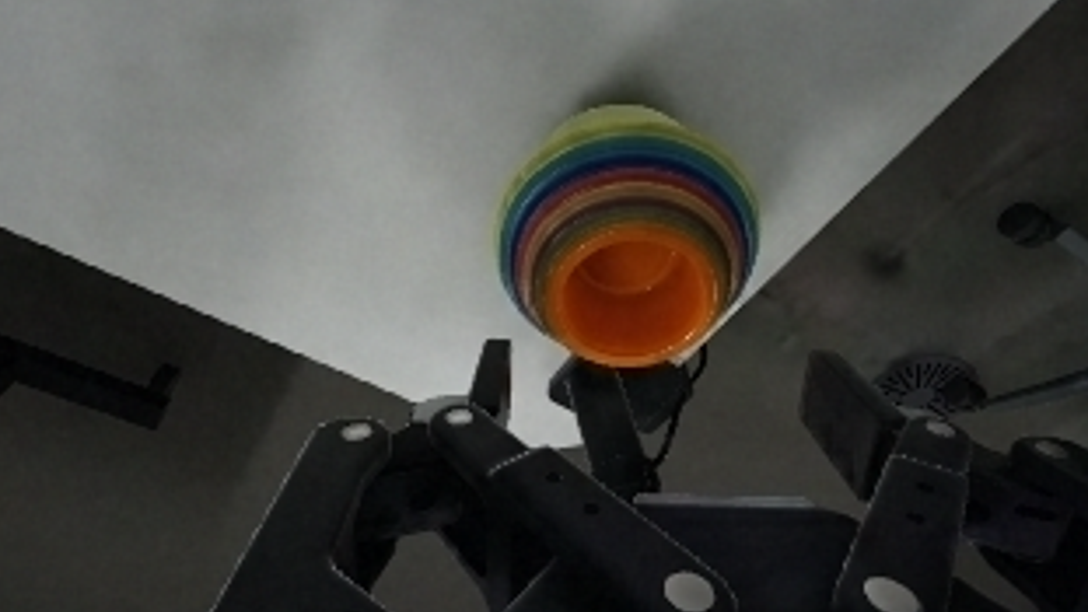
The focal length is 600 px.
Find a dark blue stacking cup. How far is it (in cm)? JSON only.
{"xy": [533, 208], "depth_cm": 17.4}
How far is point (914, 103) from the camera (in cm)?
21.1
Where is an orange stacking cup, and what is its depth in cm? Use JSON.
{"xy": [655, 292], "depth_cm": 20.2}
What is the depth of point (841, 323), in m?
1.05
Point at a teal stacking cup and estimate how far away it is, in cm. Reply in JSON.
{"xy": [634, 141], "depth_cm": 16.6}
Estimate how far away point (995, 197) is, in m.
0.90
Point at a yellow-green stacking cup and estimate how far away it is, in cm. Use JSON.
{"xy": [589, 134], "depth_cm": 17.0}
